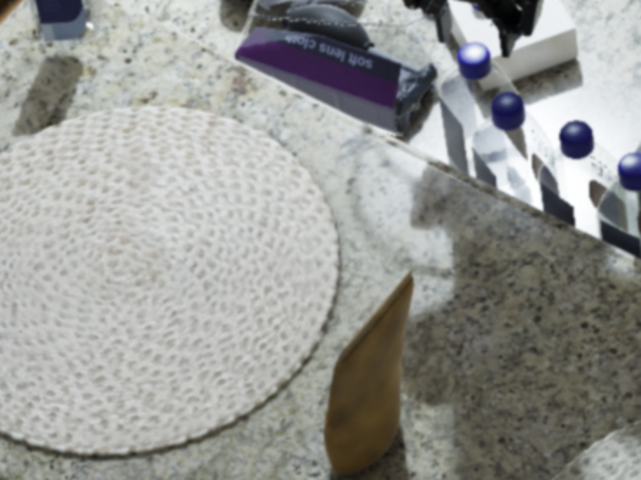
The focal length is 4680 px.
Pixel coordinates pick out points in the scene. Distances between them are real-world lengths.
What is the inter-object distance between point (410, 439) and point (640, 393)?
0.20 m

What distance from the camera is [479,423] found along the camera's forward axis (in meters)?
4.06

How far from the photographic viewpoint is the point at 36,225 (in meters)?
4.24

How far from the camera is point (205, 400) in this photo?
4.10 meters

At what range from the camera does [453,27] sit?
445.6cm

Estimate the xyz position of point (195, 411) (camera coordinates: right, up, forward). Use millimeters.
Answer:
(-109, -150, 4093)

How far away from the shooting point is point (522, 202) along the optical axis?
4203mm

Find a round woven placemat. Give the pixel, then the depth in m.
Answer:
(91, 315), 4.170 m

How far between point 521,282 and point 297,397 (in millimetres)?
227

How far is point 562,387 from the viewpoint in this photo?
4.07m

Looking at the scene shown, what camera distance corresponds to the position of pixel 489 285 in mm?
4146

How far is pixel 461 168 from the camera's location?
4326 mm

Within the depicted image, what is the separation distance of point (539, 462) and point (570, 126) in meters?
0.32

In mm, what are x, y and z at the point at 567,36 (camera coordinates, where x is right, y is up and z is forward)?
(233, 192, 4412)

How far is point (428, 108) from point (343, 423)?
553 mm
